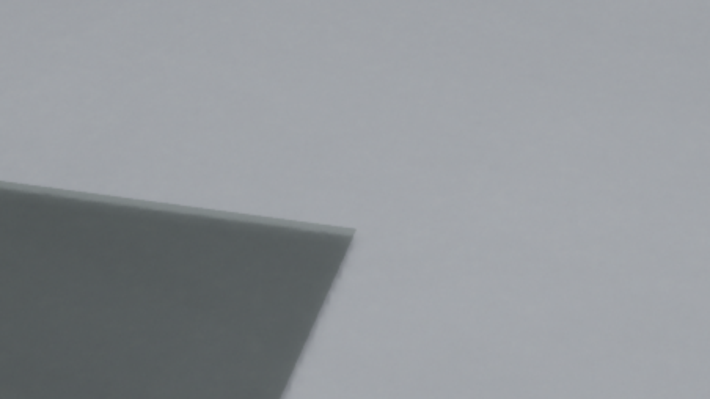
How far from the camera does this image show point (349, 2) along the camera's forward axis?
0.720 ft

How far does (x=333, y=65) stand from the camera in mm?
205

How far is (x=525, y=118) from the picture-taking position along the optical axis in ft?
0.621

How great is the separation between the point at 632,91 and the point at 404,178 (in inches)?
1.48

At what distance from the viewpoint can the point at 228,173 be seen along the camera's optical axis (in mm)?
187

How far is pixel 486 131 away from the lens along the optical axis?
18.8 centimetres

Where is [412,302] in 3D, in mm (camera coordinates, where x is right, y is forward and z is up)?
(7, 162, -13)

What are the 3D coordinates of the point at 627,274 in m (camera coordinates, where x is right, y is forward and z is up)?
(0.034, 0.162, -0.009)

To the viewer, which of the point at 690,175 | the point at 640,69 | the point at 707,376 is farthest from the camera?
the point at 640,69

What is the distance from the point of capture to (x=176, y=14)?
0.729 feet

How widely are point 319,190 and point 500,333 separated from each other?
38 millimetres

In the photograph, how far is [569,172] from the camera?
7.03 inches

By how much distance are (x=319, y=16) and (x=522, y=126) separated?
4.6 cm

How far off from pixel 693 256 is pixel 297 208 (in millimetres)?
53

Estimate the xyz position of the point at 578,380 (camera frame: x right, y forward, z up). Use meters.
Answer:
(0.026, 0.149, -0.021)

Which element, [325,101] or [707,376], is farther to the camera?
[325,101]

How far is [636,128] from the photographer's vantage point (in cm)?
18.5

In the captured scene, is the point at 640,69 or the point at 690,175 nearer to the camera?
the point at 690,175

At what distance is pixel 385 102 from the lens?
196 millimetres

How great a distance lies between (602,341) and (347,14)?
84mm

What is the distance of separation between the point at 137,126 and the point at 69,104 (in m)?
0.014

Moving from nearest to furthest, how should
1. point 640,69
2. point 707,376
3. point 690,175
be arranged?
point 707,376
point 690,175
point 640,69

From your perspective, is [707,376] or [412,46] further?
[412,46]
